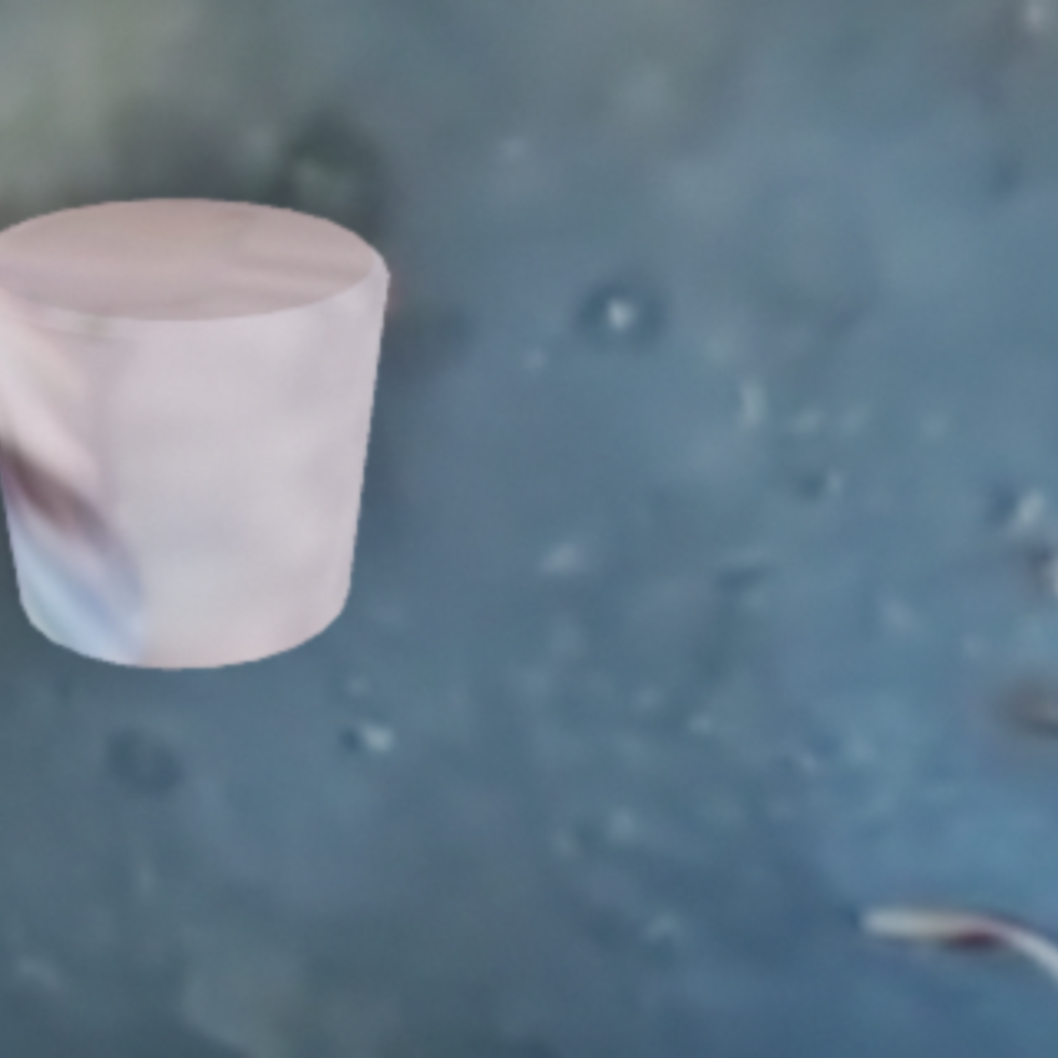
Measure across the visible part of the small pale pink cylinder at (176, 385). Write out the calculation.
True size ~ 7.3 cm
Edges: (176, 198), (176, 667)
Size in pixels = 667 - 198 = 469 px
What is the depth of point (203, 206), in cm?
30.1
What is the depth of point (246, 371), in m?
0.259
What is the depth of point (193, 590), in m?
0.274
